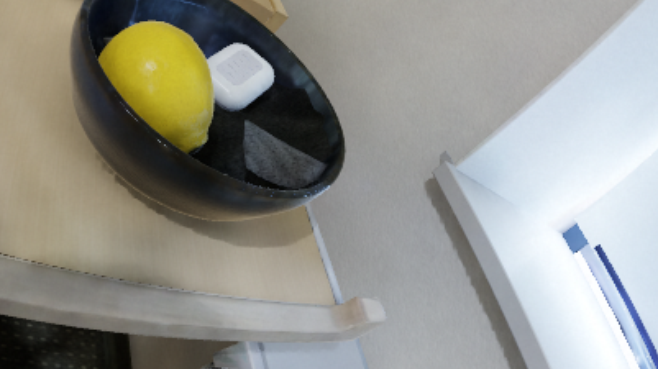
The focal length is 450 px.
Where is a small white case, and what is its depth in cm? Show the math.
Pixel: (238, 71)
Endpoints: (216, 53), (255, 100)
Size in pixels = sqrt((255 - 216)^2 + (100 - 53)^2) = 61 px
Real size: about 4.4 cm
Depth = focal length * real size / size in pixels = 450 * 4.4 / 61 = 32.5 cm
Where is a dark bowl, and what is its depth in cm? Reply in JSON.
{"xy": [176, 0], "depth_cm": 31.3}
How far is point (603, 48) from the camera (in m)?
0.317
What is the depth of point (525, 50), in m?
0.375
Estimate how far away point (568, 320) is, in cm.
36.5
